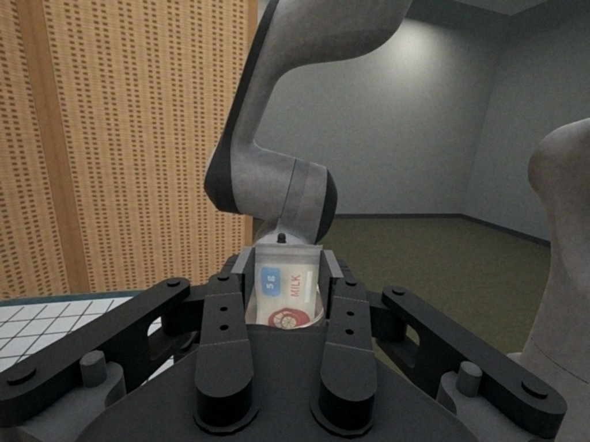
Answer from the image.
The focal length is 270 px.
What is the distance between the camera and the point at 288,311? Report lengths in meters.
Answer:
0.158
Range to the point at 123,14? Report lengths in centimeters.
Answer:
86.2
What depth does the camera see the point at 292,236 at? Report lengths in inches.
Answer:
13.3
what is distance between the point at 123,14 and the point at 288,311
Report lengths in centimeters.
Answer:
115.0
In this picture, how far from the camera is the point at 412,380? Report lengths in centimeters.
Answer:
9.4
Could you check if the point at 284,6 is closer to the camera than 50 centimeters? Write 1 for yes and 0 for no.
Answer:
1
